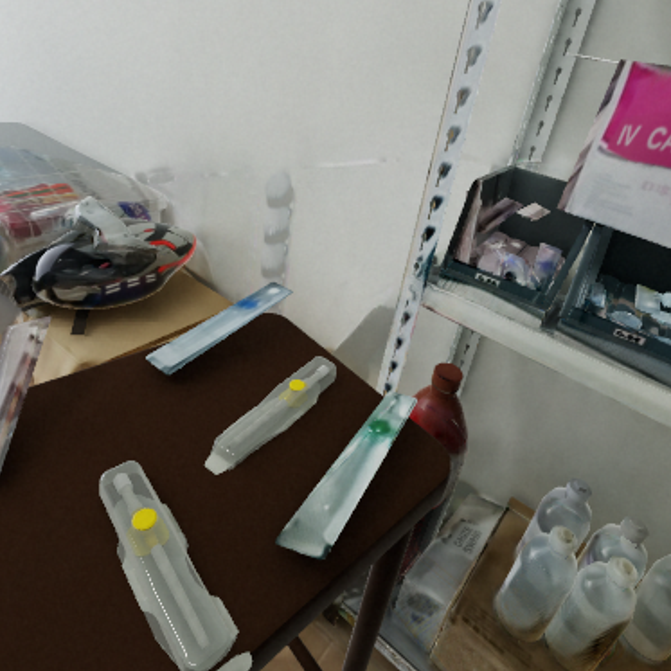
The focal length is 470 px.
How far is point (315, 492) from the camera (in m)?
0.271
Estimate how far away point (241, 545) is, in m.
0.257
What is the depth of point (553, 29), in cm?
64.2
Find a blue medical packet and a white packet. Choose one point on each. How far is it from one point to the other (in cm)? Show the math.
Blue medical packet: pixel (254, 306), depth ≈ 41.4 cm
White packet: pixel (153, 538), depth ≈ 24.1 cm
Difference in the image plane ≈ 10.7 cm
Depth difference = 41.4 - 24.1 = 17.3 cm
Total distance = √(difference in the image plane² + depth difference²) = √(10.7² + 17.3²) = 20.3 cm
